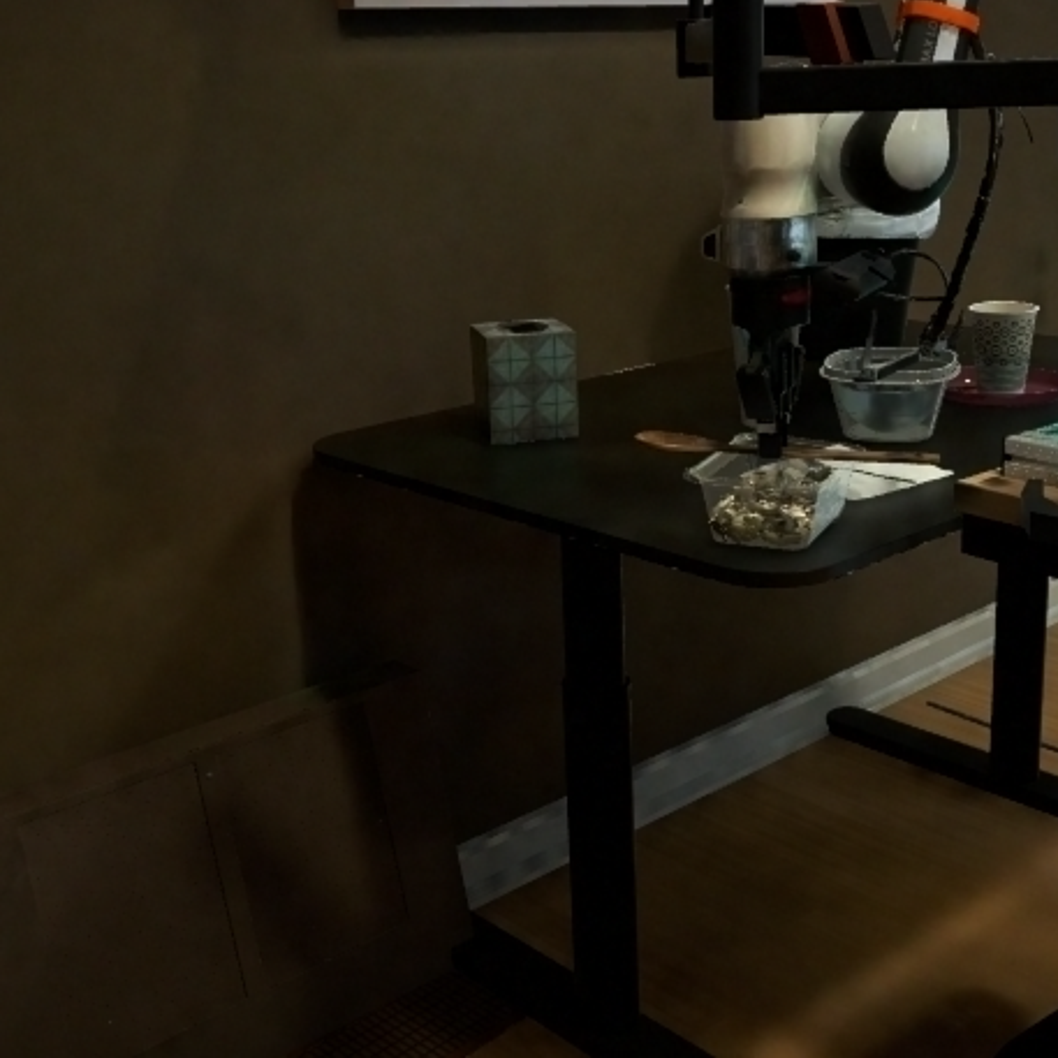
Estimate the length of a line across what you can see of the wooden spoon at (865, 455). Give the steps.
Actual size: about 14.7 cm
Edges: (782, 452), (939, 459)
Size in the image = sqrt((939 - 782)^2 + (459 - 452)^2) = 157 px
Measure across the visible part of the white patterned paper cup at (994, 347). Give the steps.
Actual size: about 7.2 cm
Edges: (972, 347), (1030, 347)
Size in the image = 1030 - 972 = 58 px
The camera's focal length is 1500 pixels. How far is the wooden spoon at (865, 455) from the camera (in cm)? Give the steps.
Depth = focal length * actual size / size in the image = 1500 * 14.7 / 157 = 140.4 cm
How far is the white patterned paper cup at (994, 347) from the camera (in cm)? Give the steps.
Depth = focal length * actual size / size in the image = 1500 * 7.2 / 58 = 186.2 cm
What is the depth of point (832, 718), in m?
2.695
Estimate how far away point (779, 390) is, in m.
1.403
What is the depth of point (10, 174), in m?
1.593
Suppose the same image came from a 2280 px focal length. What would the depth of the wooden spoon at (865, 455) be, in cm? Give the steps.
Depth = focal length * actual size / size in the image = 2280 * 14.7 / 157 = 213.5 cm
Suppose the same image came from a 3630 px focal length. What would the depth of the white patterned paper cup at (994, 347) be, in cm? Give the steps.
Depth = focal length * actual size / size in the image = 3630 * 7.2 / 58 = 450.6 cm
